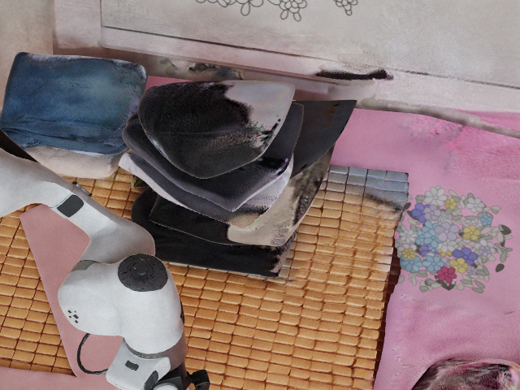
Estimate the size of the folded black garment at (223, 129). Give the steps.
Real span ≈ 23.7 cm
Endpoints: (144, 129), (279, 129)
Span in pixels = 279 - 144 = 135 px
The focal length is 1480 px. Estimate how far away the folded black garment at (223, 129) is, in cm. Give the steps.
Depth = focal length * real span / span in pixels = 1480 * 23.7 / 135 = 259.8 cm
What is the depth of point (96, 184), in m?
2.821
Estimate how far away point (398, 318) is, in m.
2.643
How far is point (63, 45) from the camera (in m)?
3.019
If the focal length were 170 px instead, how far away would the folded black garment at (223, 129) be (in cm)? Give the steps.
Depth = focal length * real span / span in pixels = 170 * 23.7 / 135 = 29.8 cm
